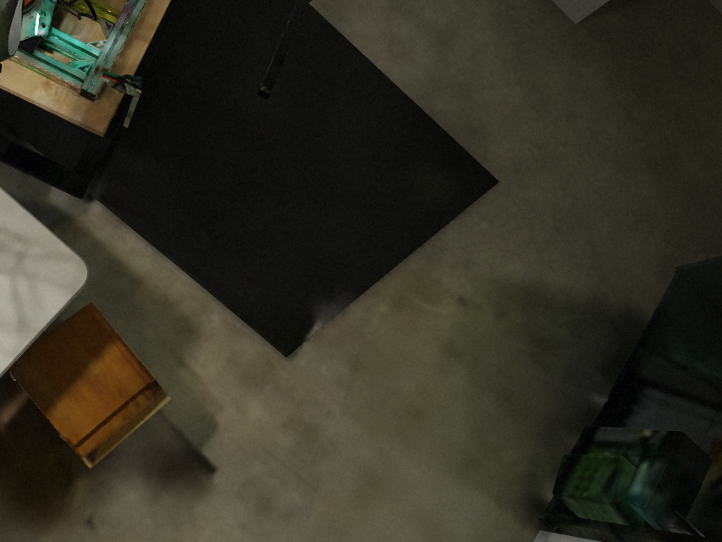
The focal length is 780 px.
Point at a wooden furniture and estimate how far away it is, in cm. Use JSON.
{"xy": [104, 384], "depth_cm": 202.3}
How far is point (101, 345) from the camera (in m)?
2.040
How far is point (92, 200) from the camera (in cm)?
264.4
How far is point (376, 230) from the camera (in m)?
2.977
